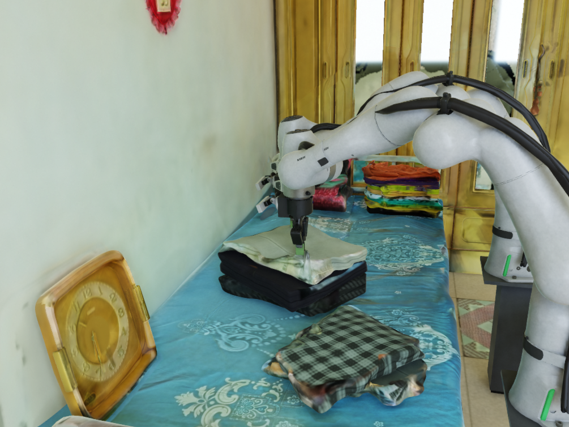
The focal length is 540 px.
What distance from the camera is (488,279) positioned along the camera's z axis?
1.727 m

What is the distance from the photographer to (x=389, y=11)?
98.48 inches

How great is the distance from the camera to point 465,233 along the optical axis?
2751 mm

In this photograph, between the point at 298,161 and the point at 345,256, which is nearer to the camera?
the point at 298,161

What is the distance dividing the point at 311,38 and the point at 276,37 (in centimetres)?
17.7

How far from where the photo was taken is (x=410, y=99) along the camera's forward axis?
1.100 m

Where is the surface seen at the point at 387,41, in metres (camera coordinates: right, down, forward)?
(0.487, -0.811, 2.542)

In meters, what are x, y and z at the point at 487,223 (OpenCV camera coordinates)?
(1.019, 0.050, 2.711)

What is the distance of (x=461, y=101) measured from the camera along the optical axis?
3.357 ft

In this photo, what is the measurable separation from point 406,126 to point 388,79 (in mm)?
1578

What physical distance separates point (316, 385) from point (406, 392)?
7.93 inches

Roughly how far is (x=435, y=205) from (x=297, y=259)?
3.355 feet

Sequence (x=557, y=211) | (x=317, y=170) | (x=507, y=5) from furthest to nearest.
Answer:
1. (x=507, y=5)
2. (x=317, y=170)
3. (x=557, y=211)

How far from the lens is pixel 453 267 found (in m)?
2.828

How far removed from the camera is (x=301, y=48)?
8.669 ft

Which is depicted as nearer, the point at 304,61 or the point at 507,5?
the point at 507,5

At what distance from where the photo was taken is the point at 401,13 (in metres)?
2.495
